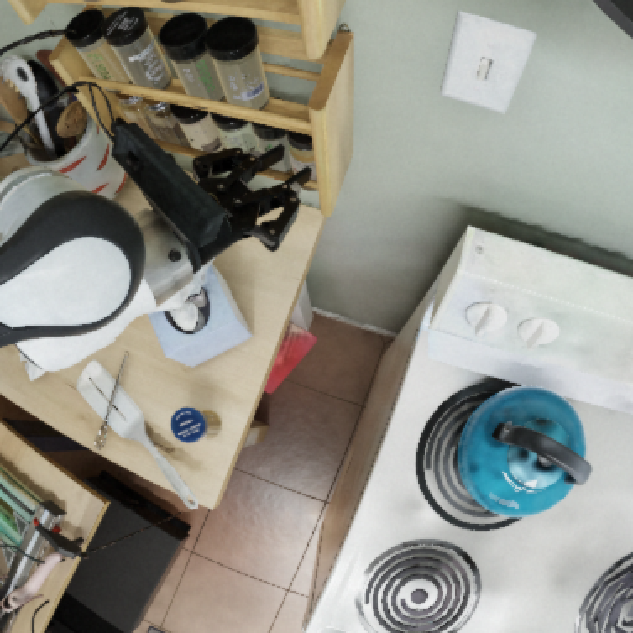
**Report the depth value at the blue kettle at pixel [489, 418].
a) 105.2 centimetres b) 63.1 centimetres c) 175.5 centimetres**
b) 63.1 centimetres

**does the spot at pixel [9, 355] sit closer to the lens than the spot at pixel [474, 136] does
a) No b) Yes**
a) No

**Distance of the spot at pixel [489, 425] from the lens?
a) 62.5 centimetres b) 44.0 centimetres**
a) 62.5 centimetres

